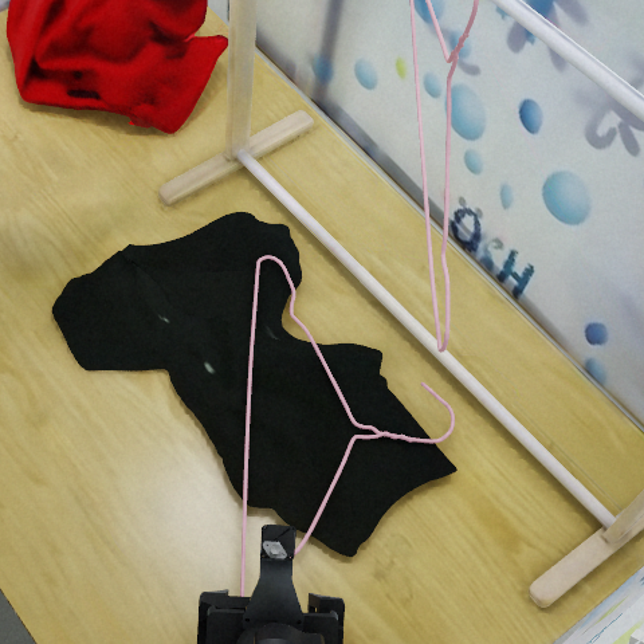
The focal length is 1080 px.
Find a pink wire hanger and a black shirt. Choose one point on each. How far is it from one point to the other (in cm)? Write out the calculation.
Pink wire hanger: at (443, 348), depth ≈ 86.6 cm
Black shirt: at (195, 283), depth ≈ 113.4 cm
Offset in the image plane ≈ 22.5 cm
Depth offset = 113.4 - 86.6 = 26.8 cm
Straight-line distance = sqrt(offset in the image plane^2 + depth offset^2) = sqrt(22.5^2 + 26.8^2) = 35.0 cm
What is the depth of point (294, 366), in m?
1.088
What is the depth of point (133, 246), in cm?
114.8
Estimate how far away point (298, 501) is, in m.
1.021
